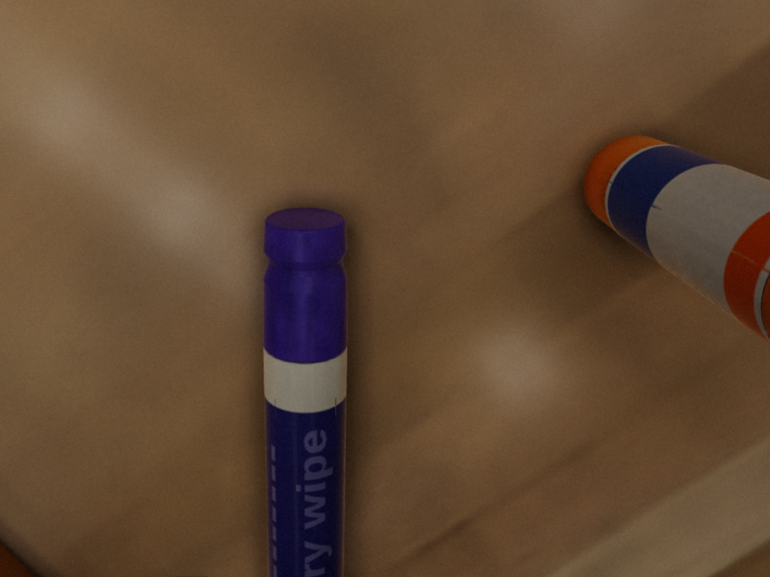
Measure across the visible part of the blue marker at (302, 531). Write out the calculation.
Physical size: about 1.7 cm
Opposite edges: (267, 531), (344, 531)
Size in the image = 344 - 267 = 77 px
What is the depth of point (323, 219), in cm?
14.1
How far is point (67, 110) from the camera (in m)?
0.14
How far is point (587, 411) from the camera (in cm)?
16.6
